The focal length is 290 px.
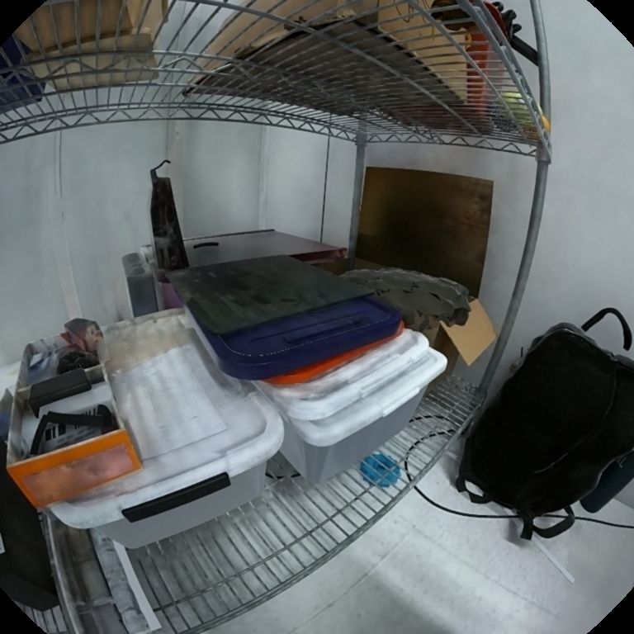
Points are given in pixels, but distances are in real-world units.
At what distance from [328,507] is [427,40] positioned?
30.73 inches

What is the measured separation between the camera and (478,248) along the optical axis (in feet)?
1.927

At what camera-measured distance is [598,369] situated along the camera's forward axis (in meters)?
0.338

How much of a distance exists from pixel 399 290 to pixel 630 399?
0.529 meters

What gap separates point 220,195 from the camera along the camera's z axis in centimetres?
106.0

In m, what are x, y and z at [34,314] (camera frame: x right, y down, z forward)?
(-1.026, -0.007, 0.680)

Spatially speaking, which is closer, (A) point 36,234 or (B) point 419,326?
(B) point 419,326

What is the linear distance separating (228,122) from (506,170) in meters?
1.009

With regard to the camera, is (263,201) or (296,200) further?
(263,201)

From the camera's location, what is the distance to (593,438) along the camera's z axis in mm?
311

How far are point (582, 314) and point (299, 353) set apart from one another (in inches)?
24.44

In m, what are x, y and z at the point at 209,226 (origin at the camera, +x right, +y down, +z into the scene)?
(-0.443, -0.371, 1.083)

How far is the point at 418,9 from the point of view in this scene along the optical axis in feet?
0.376

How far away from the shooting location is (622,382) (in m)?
0.299

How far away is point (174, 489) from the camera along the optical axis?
0.695 ft

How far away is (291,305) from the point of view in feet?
1.483

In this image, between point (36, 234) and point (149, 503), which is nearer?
point (149, 503)
